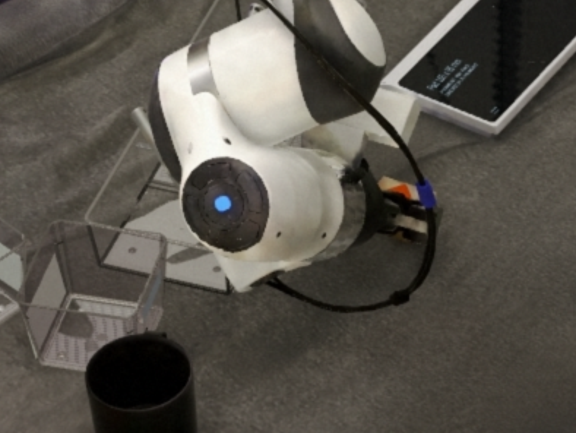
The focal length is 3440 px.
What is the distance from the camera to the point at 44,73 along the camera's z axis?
3.035 meters

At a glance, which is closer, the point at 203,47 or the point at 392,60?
the point at 203,47

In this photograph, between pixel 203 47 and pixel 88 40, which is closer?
pixel 203 47

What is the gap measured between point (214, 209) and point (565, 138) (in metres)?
0.492

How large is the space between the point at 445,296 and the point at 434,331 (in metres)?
0.041

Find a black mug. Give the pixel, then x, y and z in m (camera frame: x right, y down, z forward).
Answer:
[127,370], at (-0.124, 0.119, 2.660)

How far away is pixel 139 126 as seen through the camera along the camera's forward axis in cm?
288.2

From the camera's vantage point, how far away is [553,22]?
3.015m

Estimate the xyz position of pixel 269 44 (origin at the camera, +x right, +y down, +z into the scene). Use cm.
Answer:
(-1.4, -12.8, 255.6)

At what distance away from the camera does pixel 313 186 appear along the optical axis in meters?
2.587

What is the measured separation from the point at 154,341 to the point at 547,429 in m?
0.316

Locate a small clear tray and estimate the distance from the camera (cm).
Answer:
(97,296), 281.5 cm

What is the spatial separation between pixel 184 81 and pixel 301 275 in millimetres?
300

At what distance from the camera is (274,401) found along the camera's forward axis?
2.725 m

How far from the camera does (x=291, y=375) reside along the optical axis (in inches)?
108.12

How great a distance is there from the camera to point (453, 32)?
9.888ft

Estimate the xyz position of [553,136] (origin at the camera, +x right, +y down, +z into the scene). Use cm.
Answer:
(22.6, -6.8, 293.4)

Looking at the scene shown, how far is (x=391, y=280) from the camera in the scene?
9.244 ft
